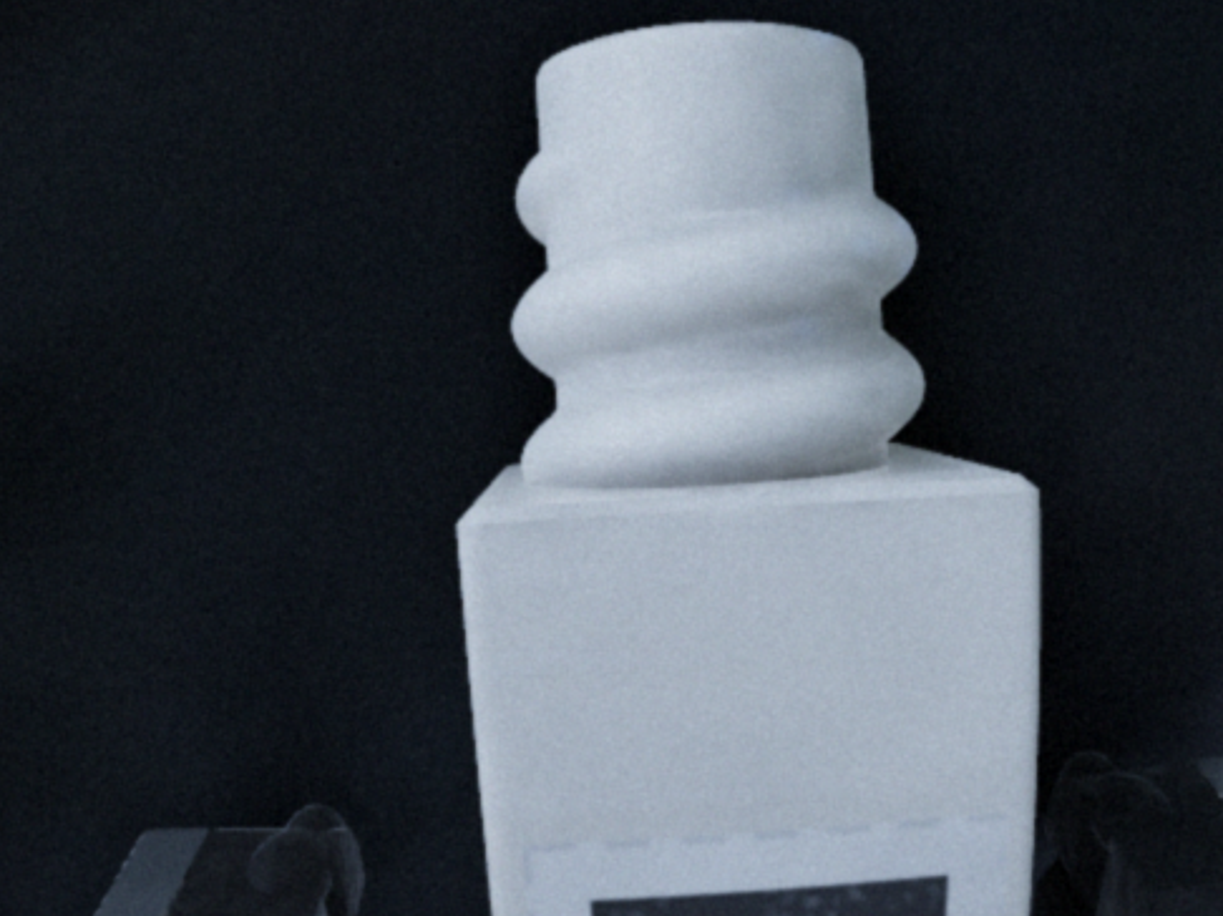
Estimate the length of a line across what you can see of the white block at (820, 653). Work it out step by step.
Real size ≈ 3.0 cm
Opposite edges: (471, 683), (1039, 635)
Size in the image = √((1039 - 471)² + (683 - 635)²) = 570 px
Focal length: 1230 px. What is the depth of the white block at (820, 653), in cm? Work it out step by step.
Depth = focal length × real size / size in the image = 1230 × 3.0 / 570 = 6.5 cm
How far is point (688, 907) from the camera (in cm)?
6.3
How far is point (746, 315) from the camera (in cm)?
6.2
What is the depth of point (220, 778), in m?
0.09
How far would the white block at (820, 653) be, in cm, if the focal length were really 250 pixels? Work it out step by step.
Depth = focal length × real size / size in the image = 250 × 3.0 / 570 = 1.3 cm
